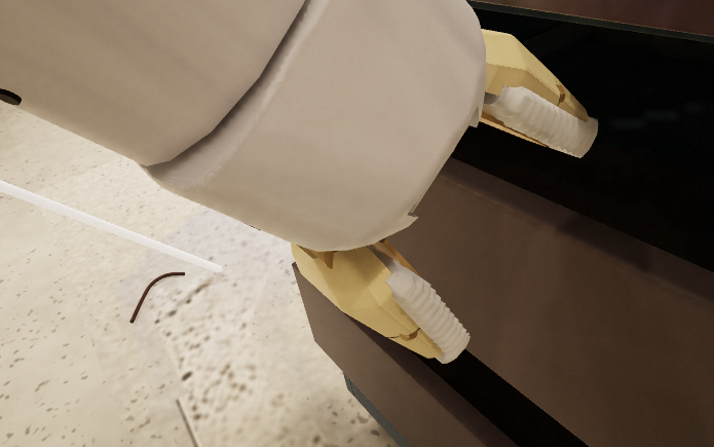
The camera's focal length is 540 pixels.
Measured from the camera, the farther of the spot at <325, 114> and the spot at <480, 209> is the spot at <480, 209>.
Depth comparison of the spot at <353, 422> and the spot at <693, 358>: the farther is the spot at <353, 422>.
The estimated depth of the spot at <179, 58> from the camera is nine centimetres.
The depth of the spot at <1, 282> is one hundred twenty-four centimetres.
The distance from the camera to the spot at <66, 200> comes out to one hundred fifty-two centimetres.
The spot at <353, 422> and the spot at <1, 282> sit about ninety-five centimetres from each other.
